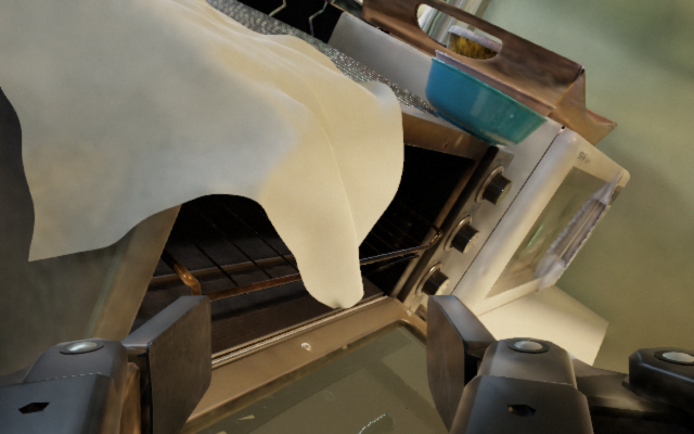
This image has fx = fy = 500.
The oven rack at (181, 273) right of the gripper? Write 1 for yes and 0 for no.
0

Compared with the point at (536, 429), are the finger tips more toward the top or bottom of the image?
top

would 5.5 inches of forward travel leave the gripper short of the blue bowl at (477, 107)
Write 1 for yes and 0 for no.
1

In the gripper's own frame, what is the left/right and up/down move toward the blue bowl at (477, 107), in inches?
4 inches to the right and 4 inches up

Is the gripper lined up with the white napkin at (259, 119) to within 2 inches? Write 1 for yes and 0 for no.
0

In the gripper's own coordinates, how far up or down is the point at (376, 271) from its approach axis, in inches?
2 inches down

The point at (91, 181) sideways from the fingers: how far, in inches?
4 inches to the left

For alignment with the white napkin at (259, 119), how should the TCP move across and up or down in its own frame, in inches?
1 inch to the left, 2 inches up

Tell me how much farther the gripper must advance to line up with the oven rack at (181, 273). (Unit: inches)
about 4 inches

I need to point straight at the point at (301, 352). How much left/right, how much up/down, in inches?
1 inch to the left; 3 inches down

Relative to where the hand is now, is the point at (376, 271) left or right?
right

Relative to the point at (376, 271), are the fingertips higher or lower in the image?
lower

